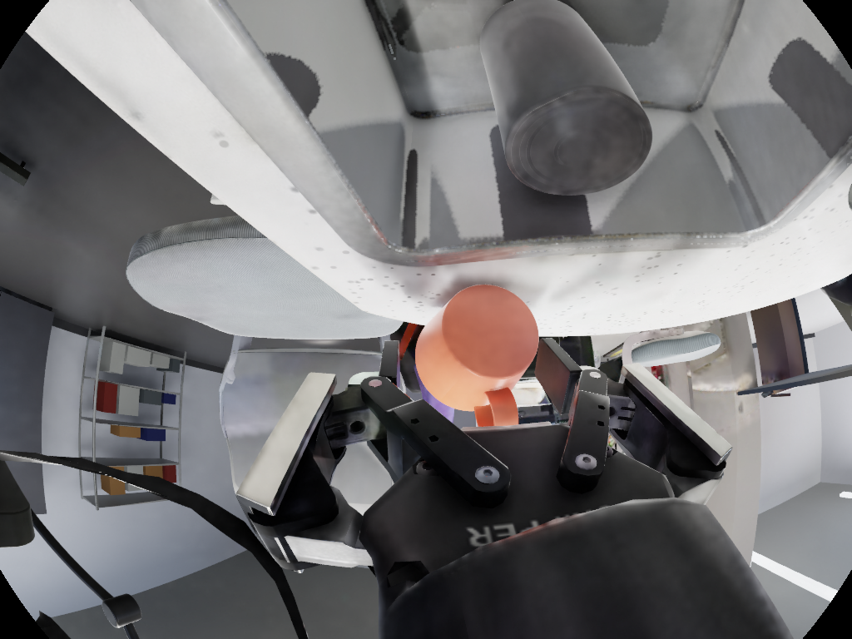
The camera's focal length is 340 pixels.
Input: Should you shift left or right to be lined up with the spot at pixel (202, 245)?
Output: left
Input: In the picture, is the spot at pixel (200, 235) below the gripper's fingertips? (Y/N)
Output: N
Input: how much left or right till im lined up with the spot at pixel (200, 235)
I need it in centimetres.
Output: left: 28.4 cm
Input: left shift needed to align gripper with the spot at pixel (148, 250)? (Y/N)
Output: Y
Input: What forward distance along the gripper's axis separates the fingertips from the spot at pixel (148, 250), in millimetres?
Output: 220 mm
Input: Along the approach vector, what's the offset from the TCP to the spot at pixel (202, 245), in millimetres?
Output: 217 mm
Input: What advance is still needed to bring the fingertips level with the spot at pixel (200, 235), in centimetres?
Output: 21.5 cm
